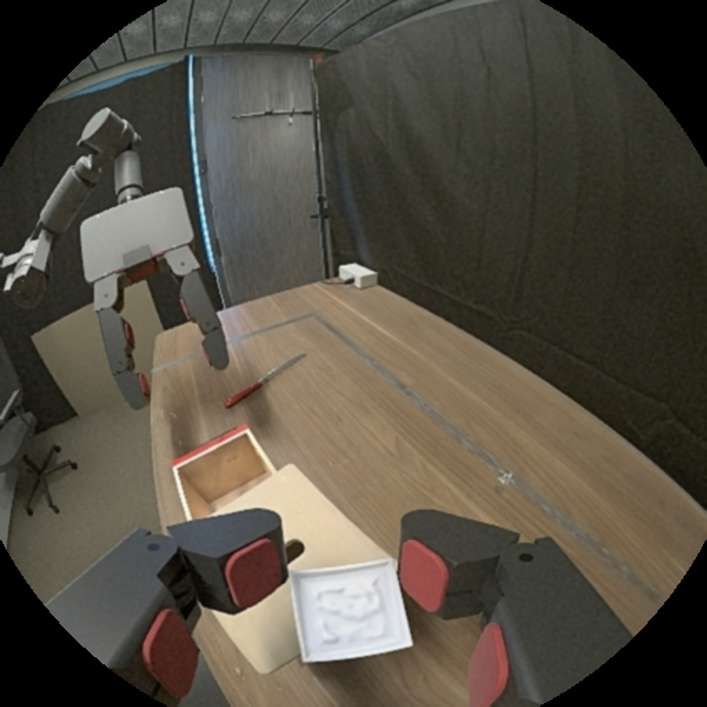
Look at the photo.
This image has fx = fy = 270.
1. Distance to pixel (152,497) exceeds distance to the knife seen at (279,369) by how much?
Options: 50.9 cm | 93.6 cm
50.9 cm
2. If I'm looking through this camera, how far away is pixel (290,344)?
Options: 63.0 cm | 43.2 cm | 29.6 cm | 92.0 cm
63.0 cm
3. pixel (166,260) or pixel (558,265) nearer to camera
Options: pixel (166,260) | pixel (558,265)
pixel (166,260)
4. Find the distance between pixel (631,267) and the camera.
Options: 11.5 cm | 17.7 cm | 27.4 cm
27.4 cm
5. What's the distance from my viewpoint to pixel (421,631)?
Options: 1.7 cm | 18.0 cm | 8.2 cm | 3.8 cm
18.0 cm
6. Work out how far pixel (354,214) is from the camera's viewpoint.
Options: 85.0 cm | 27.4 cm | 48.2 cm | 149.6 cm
85.0 cm
